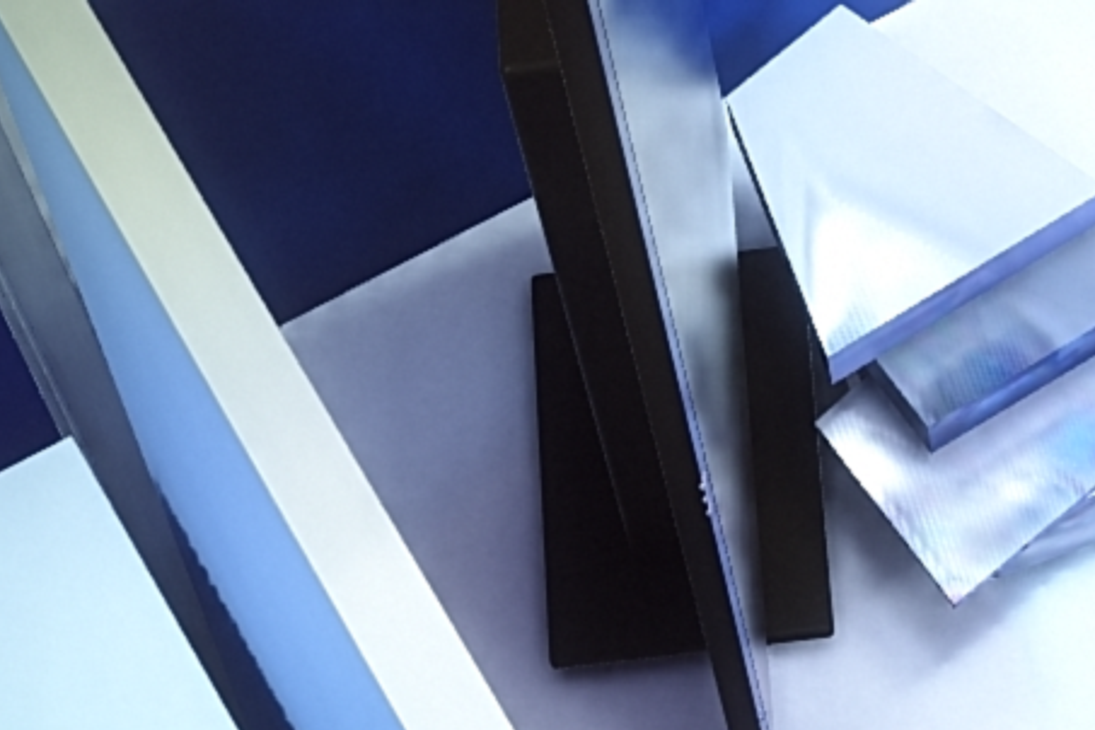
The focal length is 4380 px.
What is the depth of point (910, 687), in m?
1.972
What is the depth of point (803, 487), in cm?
201.7
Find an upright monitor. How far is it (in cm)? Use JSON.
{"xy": [636, 163], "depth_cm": 151.0}
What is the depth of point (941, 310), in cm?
197.2
